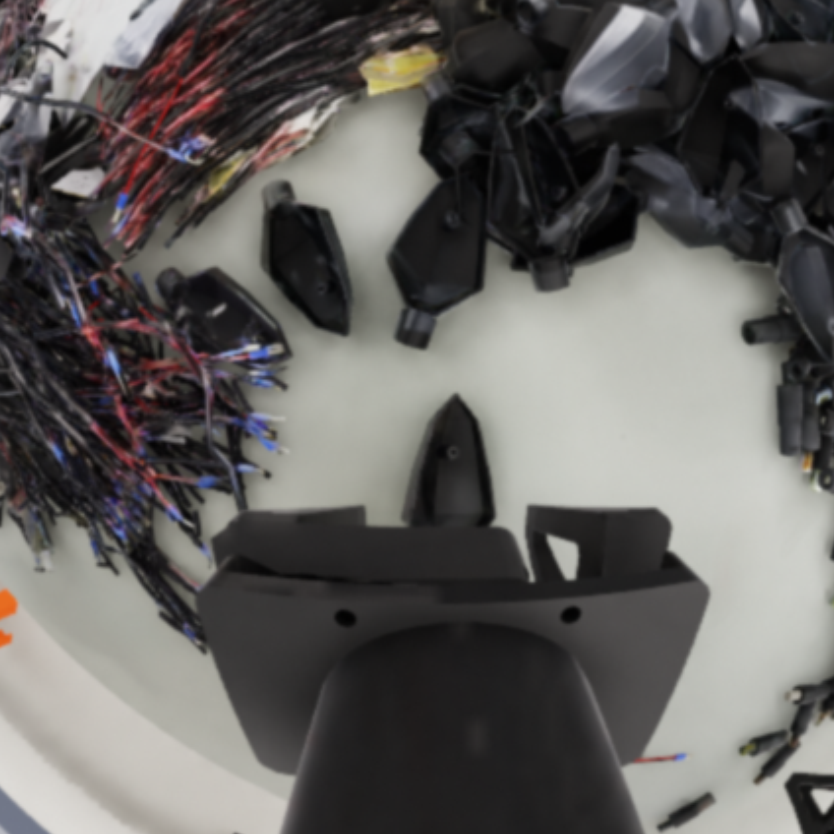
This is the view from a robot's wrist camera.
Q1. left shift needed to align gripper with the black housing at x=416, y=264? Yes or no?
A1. yes

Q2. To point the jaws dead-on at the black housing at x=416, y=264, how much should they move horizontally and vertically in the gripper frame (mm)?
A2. You'd move 14 mm to the left and 110 mm up.

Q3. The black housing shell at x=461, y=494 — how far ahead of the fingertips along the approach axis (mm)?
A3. That'd be 36 mm.

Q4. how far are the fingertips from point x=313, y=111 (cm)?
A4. I estimate 23.0 cm.

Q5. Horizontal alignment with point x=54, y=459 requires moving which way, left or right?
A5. left

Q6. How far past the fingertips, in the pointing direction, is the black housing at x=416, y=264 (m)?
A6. That'd be 0.048 m.

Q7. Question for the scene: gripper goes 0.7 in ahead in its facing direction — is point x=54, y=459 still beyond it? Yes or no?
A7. yes

